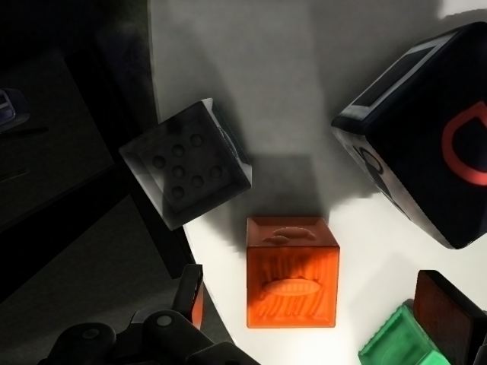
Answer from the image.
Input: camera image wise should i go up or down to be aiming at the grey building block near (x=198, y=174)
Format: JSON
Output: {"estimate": "up"}
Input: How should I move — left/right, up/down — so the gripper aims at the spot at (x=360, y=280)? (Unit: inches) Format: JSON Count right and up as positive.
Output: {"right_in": 2.4, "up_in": -2.3}
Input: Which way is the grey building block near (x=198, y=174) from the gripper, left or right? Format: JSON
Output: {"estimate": "left"}
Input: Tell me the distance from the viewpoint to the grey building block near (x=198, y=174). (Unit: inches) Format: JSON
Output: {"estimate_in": 8.4}
